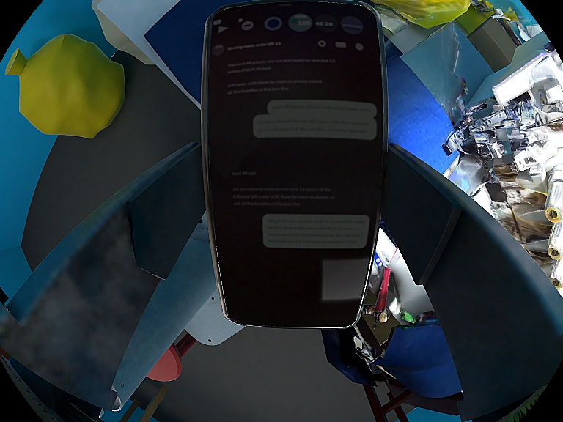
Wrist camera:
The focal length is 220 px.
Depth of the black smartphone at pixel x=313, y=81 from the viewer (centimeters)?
Around 7.3 cm.
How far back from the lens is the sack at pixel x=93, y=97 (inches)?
That's 26.6 in.
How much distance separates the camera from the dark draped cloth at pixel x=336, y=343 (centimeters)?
Around 72.0 cm.
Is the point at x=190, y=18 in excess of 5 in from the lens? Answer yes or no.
Yes
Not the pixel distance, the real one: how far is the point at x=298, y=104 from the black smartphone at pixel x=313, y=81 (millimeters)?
Around 11 mm, point to point.
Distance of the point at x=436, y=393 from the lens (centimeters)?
The depth is 20.7 cm.
